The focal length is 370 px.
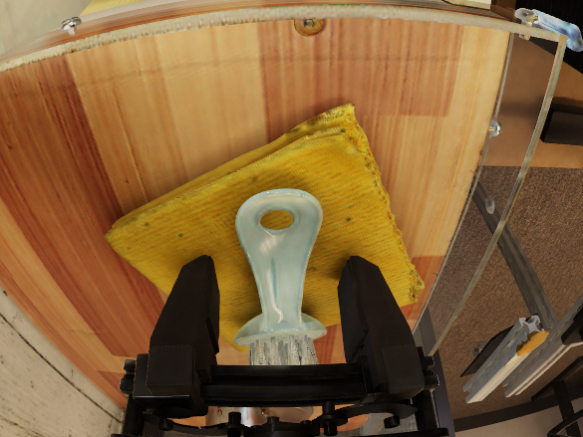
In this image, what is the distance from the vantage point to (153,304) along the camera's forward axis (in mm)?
175

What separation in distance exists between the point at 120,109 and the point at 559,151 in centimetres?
68.8

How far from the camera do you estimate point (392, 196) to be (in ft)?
0.43

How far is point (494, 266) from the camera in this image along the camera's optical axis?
3.296 ft

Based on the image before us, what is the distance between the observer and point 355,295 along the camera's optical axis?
11.7cm

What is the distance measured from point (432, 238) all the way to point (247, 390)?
0.10 meters

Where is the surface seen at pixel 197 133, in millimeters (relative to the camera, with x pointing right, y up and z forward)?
(-30, 27, 112)

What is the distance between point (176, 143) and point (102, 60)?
3.7 centimetres

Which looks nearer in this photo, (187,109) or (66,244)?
(187,109)

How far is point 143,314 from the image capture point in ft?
0.60

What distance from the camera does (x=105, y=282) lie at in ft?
0.53

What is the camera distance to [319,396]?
99 mm

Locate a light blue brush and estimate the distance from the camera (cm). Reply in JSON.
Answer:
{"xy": [292, 327], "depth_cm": 13.8}

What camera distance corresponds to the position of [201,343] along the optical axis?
10.0 cm

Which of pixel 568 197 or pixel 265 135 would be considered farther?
pixel 568 197

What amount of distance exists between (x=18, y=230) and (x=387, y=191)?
0.16m

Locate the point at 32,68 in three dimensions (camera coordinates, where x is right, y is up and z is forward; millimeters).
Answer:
(-82, 49, 90)

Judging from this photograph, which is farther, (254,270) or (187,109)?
(254,270)
